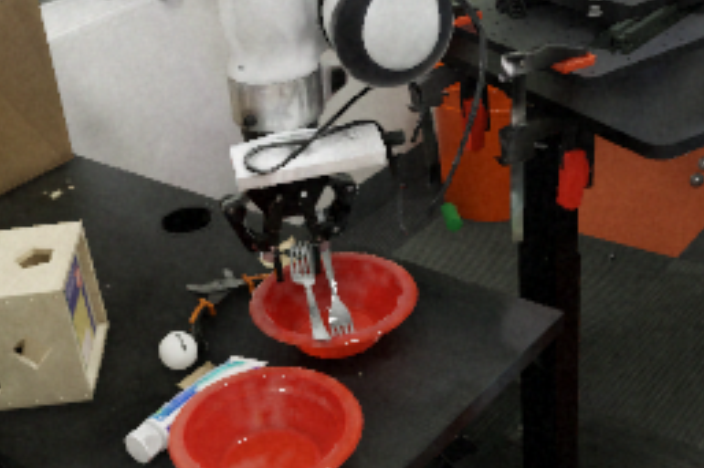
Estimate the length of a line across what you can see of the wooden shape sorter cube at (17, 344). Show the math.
Real size ~ 19.4 cm
Edge pixels: (4, 230), (25, 407)
Size in the image = sqrt((25 - 4)**2 + (407 - 230)**2) = 178 px
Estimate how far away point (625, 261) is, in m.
2.50
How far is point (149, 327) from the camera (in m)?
1.19
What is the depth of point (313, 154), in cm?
91.4
